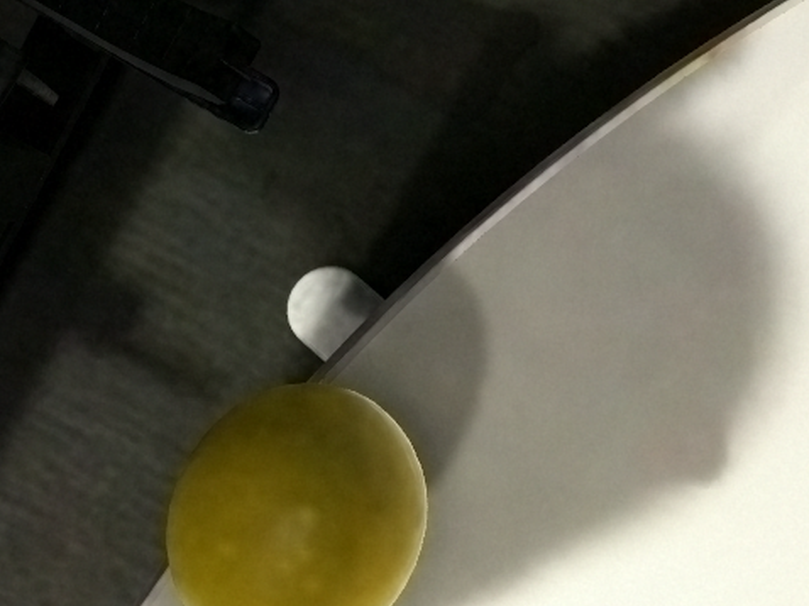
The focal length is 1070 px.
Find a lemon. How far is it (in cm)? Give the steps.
Position in the image: (347, 500)
Opposite edges: (184, 465), (409, 578)
Span in pixels = sqrt((409 - 184)**2 + (578 - 465)**2) = 252 px
True span ~ 5.2 cm
Distance from the camera = focal length * true span / span in pixels = 1070 * 5.2 / 252 = 22.1 cm
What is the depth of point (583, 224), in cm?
25.5
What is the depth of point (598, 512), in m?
0.260
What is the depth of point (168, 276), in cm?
99.4
